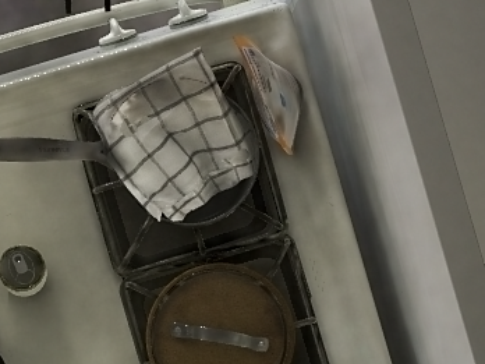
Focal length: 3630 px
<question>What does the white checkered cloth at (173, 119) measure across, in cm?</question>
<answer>16</answer>
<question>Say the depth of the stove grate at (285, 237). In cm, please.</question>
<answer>445</answer>
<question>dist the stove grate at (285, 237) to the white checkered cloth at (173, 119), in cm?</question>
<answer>23</answer>
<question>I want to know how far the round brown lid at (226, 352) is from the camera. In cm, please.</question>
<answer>439</answer>
